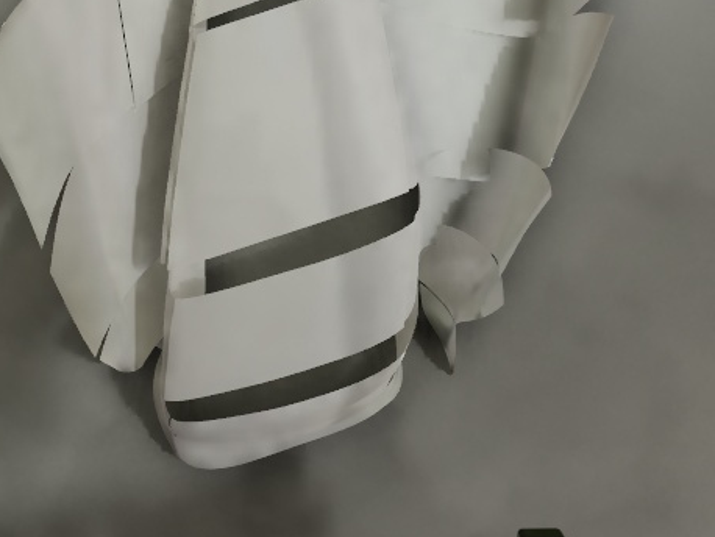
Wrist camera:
Q: Is the white tissue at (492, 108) on the left or right of the gripper as seen in the photo?
A: right
Q: If the end effector travels 4.4 cm straight along where it's pointed, does it stop short of the white tissue?
A: Yes
Q: How far must the end effector travel sideways and vertically to aim directly at the spot at (253, 294) in centimeters? No need to be exact.
A: 0 right; 4 up
Q: Does the hand have to go higher or lower in its camera image to point at the white tissue?
A: up
